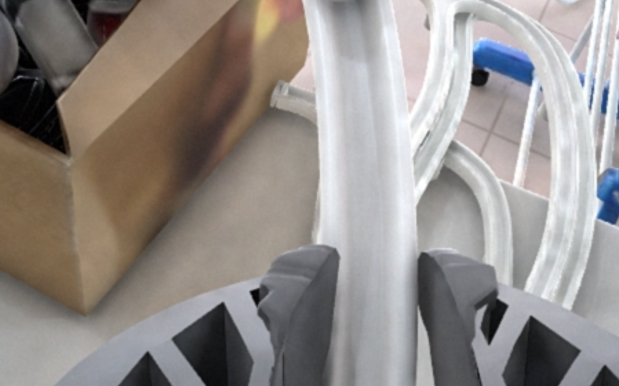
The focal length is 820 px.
Of the two, the spot at pixel (592,374) and the spot at pixel (377,334), the farther is the spot at pixel (377,334).
The depth of the spot at pixel (77,80) is 13.3 inches.
Seen from the camera, the spot at pixel (116,378) lies at a depth of 3.0 inches.
Looking through the camera, the spot at pixel (159,305) is about 17.5 inches away.
